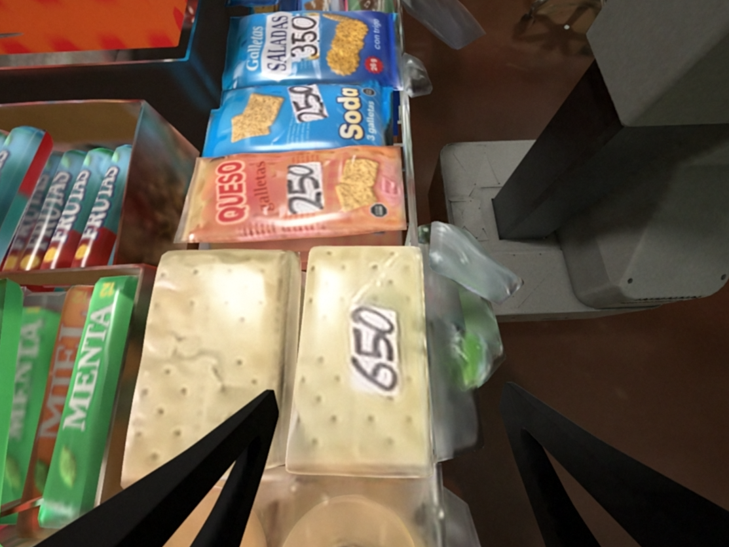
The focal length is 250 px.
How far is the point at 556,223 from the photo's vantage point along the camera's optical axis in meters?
0.528

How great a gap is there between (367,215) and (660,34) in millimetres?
375

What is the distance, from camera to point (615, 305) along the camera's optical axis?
509mm

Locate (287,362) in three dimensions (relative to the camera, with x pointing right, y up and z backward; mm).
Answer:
(-33, -40, -116)

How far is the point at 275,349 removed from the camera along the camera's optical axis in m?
0.112

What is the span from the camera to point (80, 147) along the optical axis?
20.3cm

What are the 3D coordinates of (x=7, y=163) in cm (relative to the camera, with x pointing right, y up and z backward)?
(-20.5, 6.4, -16.5)

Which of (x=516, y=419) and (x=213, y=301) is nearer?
(x=516, y=419)

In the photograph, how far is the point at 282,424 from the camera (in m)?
0.108

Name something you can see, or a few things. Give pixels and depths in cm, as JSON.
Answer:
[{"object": "blue cracker pack", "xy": [255, 61], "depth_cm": 18.1}, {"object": "salmon orange cracker pack", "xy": [372, 173], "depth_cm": 13.3}, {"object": "fruit candy roll", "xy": [5, 176], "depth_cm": 16.3}, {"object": "pale cracker pack", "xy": [388, 414], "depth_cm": 9.6}, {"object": "green candy stick", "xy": [80, 490], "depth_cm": 9.9}]

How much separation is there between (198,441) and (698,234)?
29.18 inches

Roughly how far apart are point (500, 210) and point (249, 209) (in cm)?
62.8

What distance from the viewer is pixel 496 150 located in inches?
27.07

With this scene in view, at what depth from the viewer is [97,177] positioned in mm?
178

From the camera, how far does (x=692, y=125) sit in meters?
0.285

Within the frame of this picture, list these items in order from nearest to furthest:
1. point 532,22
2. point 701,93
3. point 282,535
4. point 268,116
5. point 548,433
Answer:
1. point 548,433
2. point 282,535
3. point 268,116
4. point 701,93
5. point 532,22

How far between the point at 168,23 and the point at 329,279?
0.172 m

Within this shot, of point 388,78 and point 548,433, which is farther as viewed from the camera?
point 388,78
